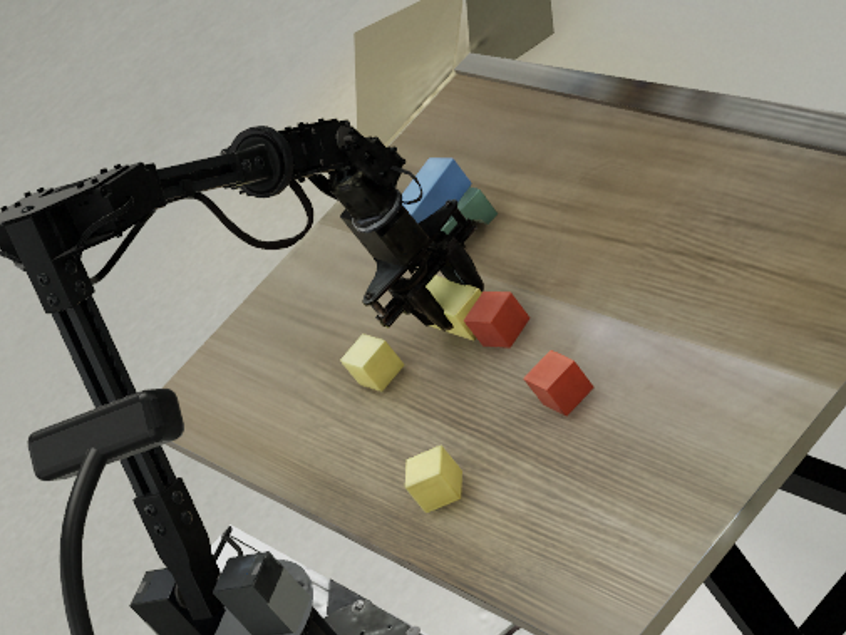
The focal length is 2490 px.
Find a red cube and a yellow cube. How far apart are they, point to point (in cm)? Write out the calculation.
Red cube: pixel (493, 320), depth ≈ 176.7 cm
Yellow cube: pixel (372, 359), depth ≈ 182.4 cm
Gap in the image plane ≈ 8.9 cm
Depth gap = 182.4 - 176.7 = 5.7 cm
Distance = sqrt(gap in the image plane^2 + depth gap^2) = sqrt(8.9^2 + 5.7^2) = 10.6 cm
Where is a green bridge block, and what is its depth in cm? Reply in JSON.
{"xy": [478, 201], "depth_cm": 189.9}
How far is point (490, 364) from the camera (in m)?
1.781
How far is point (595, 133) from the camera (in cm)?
191.2
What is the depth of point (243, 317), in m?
2.025
